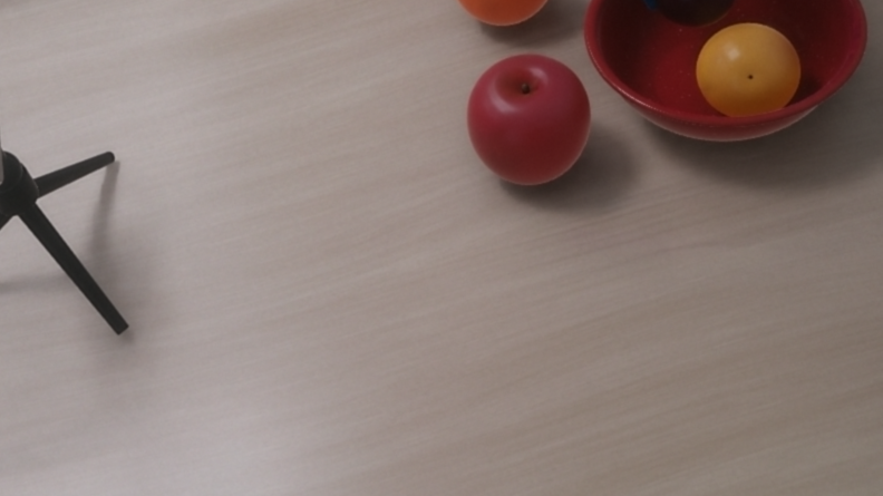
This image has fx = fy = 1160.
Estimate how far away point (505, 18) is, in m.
0.80
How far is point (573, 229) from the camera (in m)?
0.70
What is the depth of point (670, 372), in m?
0.63
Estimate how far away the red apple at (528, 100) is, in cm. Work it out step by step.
Real span ≈ 8.0 cm
Edges: (528, 53), (528, 184)
Span in pixels = 184 − 53 = 131 px
Distance = focal length × real span / span in pixels = 1160 × 8.0 / 131 = 70.8 cm
